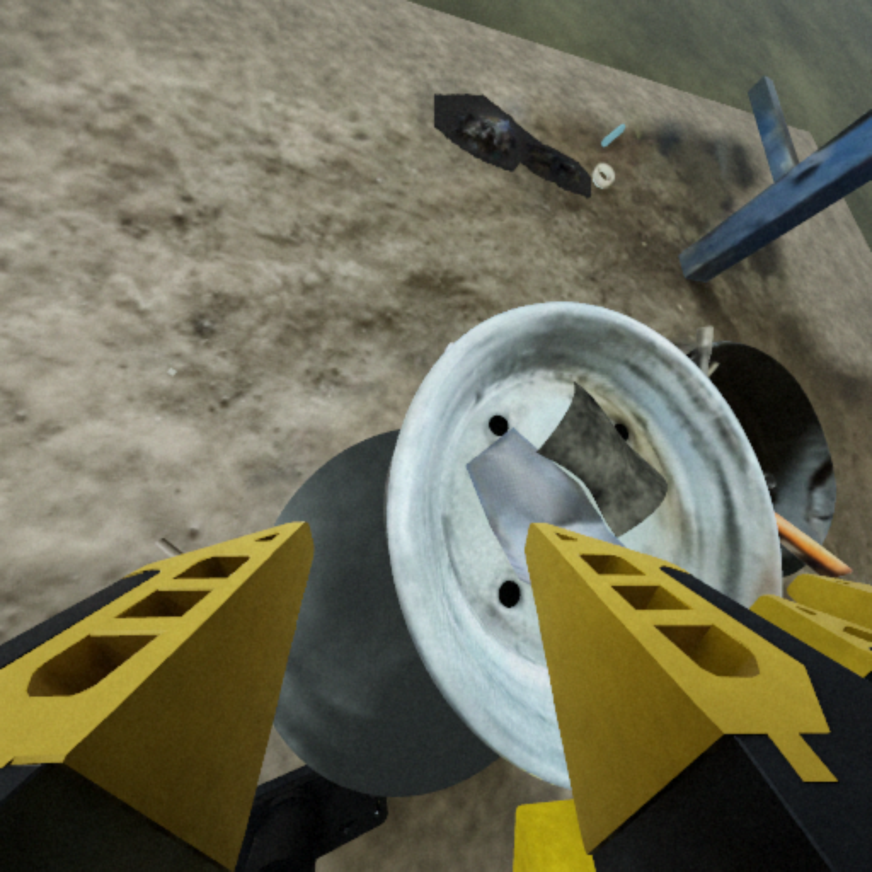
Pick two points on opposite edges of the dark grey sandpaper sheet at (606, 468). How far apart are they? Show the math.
Actual size ≈ 7.0 cm
Opposite edges: (561, 420), (650, 515)
Size in pixels = √((650 - 561)² + (515 - 420)²) = 130 px
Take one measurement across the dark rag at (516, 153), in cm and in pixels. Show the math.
Actual size ≈ 37.0 cm
Opposite edges: (434, 94), (570, 192)
Size in pixels = √((570 - 434)² + (192 - 94)²) = 168 px
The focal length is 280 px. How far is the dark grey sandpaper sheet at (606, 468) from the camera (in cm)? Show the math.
Distance = focal length · actual size / size in pixels = 280 · 7.0 / 130 = 15.1 cm
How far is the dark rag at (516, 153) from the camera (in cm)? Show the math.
Distance = focal length · actual size / size in pixels = 280 · 37.0 / 168 = 61.7 cm
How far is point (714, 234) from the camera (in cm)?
66.0
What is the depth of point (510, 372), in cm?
14.7
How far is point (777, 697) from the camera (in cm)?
3.5
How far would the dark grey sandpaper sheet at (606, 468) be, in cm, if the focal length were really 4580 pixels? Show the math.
Distance = focal length · actual size / size in pixels = 4580 · 7.0 / 130 = 246.6 cm
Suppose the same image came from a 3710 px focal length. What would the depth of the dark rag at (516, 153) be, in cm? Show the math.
Distance = focal length · actual size / size in pixels = 3710 · 37.0 / 168 = 817.1 cm
